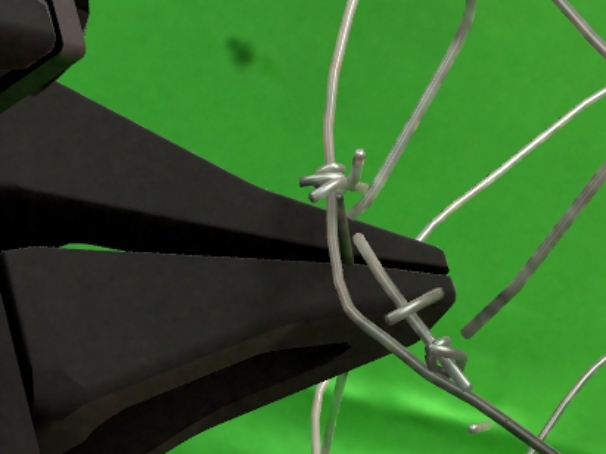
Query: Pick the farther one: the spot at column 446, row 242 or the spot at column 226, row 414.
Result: spot at column 446, row 242
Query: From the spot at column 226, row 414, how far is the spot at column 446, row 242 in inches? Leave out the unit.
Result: 10.8
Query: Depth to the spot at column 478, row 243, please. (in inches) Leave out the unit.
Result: 28.9
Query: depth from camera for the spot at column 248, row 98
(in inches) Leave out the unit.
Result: 30.3
